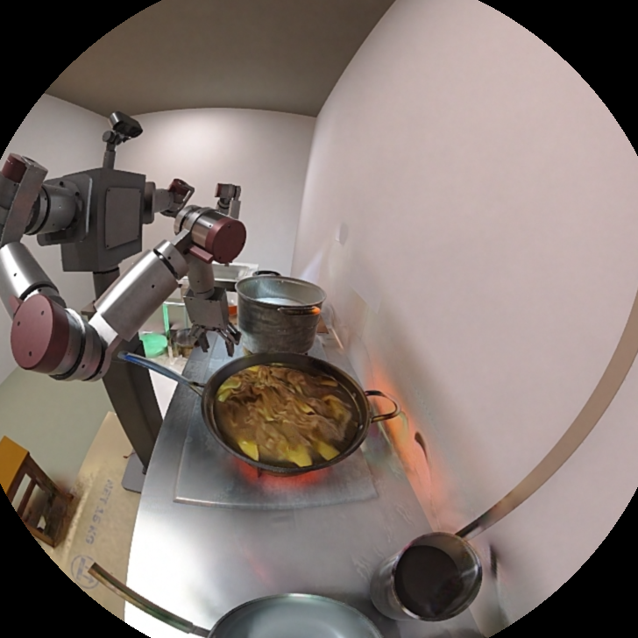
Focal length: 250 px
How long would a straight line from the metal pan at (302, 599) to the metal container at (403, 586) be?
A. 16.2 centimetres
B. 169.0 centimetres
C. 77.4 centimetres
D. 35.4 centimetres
A. 16.2 centimetres
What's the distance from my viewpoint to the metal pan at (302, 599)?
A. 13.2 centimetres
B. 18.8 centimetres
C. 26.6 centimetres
B. 18.8 centimetres
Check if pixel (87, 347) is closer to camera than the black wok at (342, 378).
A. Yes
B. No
A. Yes
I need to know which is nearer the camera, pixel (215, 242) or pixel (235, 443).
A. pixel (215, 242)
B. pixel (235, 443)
A. pixel (215, 242)
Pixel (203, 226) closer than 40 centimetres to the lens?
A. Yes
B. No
A. Yes
